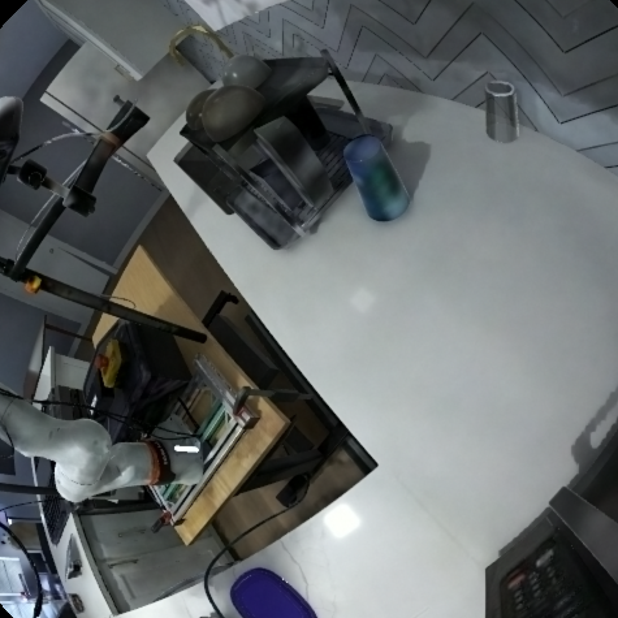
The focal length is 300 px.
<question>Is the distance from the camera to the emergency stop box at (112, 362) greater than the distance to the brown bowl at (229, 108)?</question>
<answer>yep</answer>
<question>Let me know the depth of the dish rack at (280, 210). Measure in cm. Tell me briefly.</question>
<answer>Around 46.8 centimeters.</answer>
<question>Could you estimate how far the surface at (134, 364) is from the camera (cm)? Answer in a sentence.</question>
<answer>I'd say 70.6 centimeters.</answer>
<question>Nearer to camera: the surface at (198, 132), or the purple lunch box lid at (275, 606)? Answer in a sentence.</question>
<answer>The nearer one is the purple lunch box lid at (275, 606).</answer>
